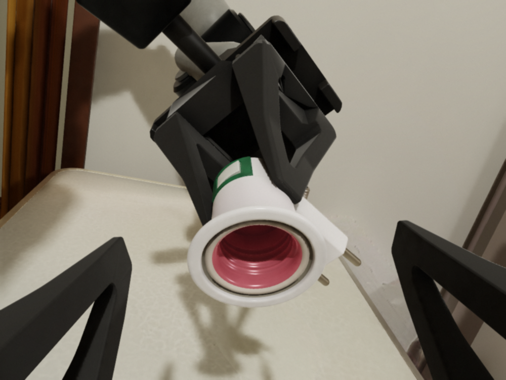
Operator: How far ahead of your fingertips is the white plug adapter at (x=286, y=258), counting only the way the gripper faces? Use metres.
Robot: 0.006 m
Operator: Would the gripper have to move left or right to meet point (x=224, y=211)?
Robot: left
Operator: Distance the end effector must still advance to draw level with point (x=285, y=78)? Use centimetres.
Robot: 9.0 cm
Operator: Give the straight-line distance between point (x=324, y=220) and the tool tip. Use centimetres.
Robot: 4.8 cm
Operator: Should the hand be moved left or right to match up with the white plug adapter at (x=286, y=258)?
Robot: right
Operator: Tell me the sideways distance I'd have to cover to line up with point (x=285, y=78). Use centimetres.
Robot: right 1.7 cm
